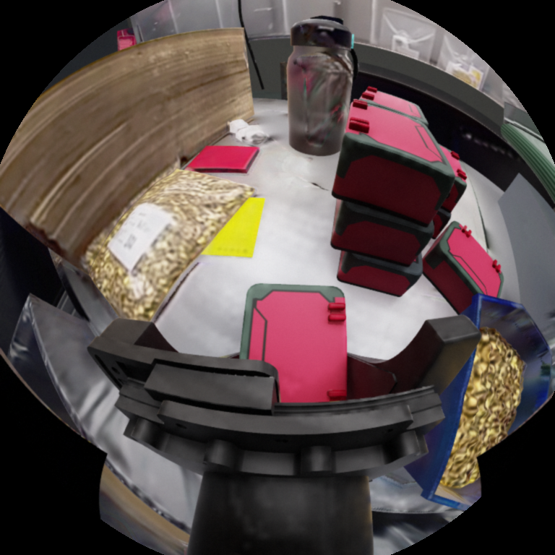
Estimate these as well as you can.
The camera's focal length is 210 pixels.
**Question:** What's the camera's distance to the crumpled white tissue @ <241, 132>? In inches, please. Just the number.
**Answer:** 13

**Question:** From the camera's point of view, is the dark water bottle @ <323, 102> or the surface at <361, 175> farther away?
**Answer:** dark water bottle @ <323, 102>

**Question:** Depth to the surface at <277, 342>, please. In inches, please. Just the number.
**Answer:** 5

